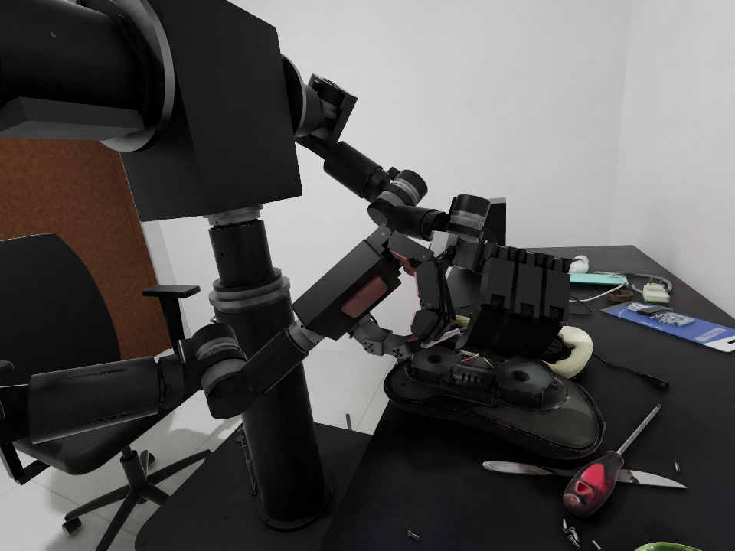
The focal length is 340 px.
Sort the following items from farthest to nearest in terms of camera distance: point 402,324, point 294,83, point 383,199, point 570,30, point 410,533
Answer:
1. point 402,324
2. point 570,30
3. point 383,199
4. point 294,83
5. point 410,533

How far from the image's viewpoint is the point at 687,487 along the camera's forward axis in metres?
0.423

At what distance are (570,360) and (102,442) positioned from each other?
122.3 centimetres

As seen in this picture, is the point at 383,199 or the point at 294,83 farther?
the point at 383,199

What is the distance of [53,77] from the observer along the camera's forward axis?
34.6 centimetres

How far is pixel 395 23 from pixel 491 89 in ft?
1.909

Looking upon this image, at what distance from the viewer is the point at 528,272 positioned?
0.422m

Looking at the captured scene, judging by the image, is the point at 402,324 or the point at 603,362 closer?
the point at 603,362

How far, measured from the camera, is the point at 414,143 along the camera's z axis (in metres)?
1.845

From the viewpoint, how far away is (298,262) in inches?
91.99

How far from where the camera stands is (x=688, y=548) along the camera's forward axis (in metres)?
0.295

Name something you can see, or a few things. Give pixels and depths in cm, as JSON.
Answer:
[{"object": "blue package", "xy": [690, 331], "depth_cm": 73.8}, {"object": "table knife", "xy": [514, 470], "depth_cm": 45.3}, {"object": "white charger", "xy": [661, 298], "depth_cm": 85.6}, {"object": "dark cover", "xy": [546, 412], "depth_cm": 50.2}, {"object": "screwdriver", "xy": [592, 487], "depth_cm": 39.4}]

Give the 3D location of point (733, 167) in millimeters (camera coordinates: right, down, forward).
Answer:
(786, -234, 816)

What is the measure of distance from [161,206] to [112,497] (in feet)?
4.516

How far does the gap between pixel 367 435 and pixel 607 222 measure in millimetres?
1463

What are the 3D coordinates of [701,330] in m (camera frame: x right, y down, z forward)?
(0.657, 0.109, 0.740)

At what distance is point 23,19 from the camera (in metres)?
0.312

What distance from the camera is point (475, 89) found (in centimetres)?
168.0
